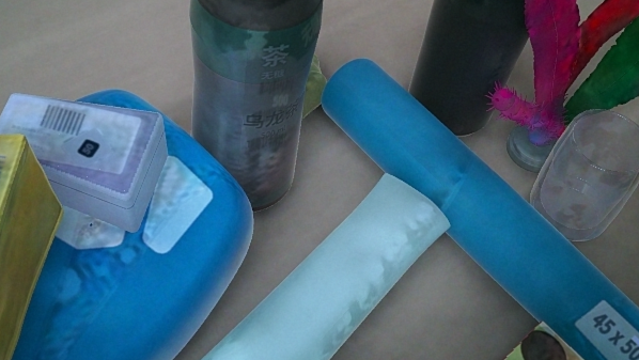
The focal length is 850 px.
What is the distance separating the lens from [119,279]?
380 mm

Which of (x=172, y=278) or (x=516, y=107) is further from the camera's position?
(x=516, y=107)

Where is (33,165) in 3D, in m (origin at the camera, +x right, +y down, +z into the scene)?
(-0.116, -0.006, 0.345)

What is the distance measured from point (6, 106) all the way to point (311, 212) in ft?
0.638

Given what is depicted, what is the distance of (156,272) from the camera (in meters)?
0.384

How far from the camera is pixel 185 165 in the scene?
418mm

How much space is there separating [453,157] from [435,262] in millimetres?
63

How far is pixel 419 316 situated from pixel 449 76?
146 mm

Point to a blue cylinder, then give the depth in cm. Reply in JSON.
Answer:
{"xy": [559, 290], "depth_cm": 45.8}

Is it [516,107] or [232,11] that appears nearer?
[232,11]

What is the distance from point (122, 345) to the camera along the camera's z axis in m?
0.365

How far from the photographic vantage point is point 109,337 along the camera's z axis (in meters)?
0.366

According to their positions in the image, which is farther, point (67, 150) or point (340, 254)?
point (340, 254)

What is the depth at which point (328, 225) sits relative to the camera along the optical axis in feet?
1.681

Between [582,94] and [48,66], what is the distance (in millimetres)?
341

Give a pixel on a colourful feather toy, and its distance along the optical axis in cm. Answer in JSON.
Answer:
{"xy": [555, 44], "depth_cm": 49.6}

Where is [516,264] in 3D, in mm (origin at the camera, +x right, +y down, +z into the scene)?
(109, 46, 470)

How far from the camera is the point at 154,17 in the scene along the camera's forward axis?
597 mm

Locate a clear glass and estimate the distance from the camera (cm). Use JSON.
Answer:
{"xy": [599, 162], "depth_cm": 53.1}

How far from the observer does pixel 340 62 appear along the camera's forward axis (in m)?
0.595
